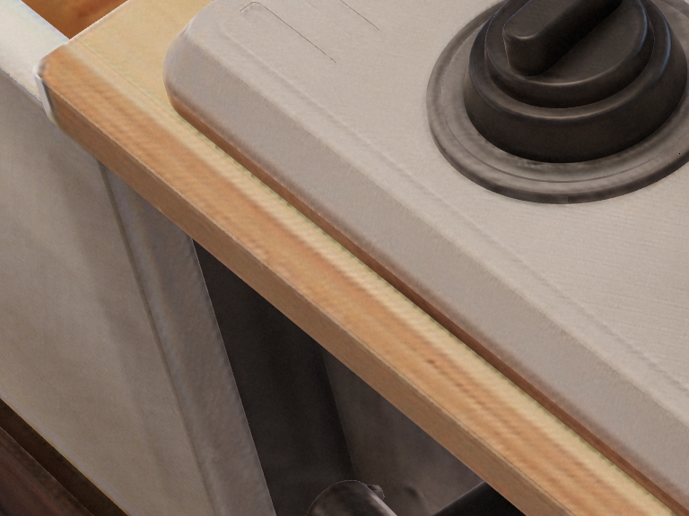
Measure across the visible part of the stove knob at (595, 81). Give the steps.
Actual size: about 3.5 cm
Edges: (464, 81), (687, 81)
Size in pixels = 687 - 464 = 223 px
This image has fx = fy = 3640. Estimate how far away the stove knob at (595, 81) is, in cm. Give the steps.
Distance from the camera = focal length * actual size / size in pixels = 3640 * 3.5 / 223 = 57.1 cm
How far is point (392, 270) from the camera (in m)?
0.577
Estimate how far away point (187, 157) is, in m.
0.608
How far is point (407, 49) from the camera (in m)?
0.600
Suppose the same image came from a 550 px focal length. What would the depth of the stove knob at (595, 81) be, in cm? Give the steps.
Distance from the camera = focal length * actual size / size in pixels = 550 * 3.5 / 223 = 8.6 cm
